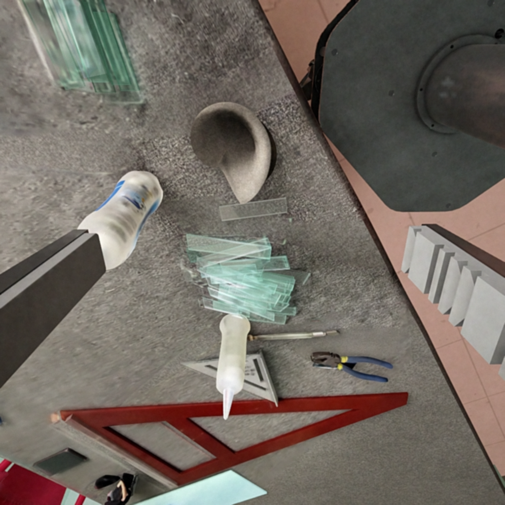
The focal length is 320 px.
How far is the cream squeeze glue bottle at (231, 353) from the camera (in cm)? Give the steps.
Physical size ≈ 4.4 cm
Opposite edges: (219, 353), (245, 355)
Size in pixels = √((245 − 219)² + (355 − 353)²) = 26 px
Distance from the camera = focal length × physical size / size in pixels = 320 × 4.4 / 26 = 54.2 cm
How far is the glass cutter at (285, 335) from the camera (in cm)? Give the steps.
Physical size ≈ 16.5 cm
Opposite edges: (257, 338), (339, 332)
Size in pixels = √((339 − 257)² + (338 − 332)²) = 82 px
Distance from the camera = focal length × physical size / size in pixels = 320 × 16.5 / 82 = 64.4 cm
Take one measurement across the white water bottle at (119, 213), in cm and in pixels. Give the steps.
Physical size ≈ 5.4 cm
Opposite edges: (105, 200), (140, 232)
Size in pixels = √((140 − 105)² + (232 − 200)²) = 47 px
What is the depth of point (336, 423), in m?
0.819
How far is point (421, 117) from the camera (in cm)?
74.2
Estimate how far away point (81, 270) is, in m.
0.072
